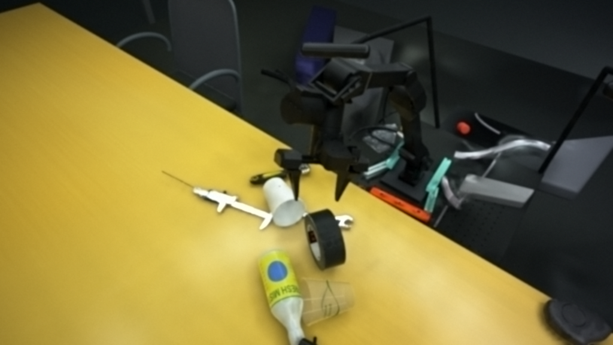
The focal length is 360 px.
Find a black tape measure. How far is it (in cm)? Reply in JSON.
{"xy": [567, 314], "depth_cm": 70.0}
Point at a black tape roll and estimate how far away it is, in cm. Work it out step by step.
Position in the image: (329, 243)
Edge pixels: (317, 210), (333, 267)
Size in pixels = √((333 − 317)² + (267 − 210)²) = 59 px
Actual size ≈ 12.2 cm
Distance = focal length × actual size ÷ size in pixels = 360 × 12.2 ÷ 59 = 74.4 cm
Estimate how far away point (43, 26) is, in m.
1.662
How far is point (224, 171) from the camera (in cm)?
101.0
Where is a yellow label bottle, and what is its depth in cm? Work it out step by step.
Position in the image: (284, 303)
Edge pixels: (268, 250), (299, 342)
Size in pixels = √((299 − 268)² + (342 − 250)²) = 97 px
Actual size ≈ 18.9 cm
Distance = focal length × actual size ÷ size in pixels = 360 × 18.9 ÷ 97 = 70.1 cm
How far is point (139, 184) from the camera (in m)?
0.973
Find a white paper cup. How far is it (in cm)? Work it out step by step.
Position in the image: (282, 216)
Edge pixels: (263, 186), (298, 221)
Size in pixels = √((298 − 263)² + (221 − 186)²) = 49 px
Actual size ≈ 12.6 cm
Distance = focal length × actual size ÷ size in pixels = 360 × 12.6 ÷ 49 = 92.6 cm
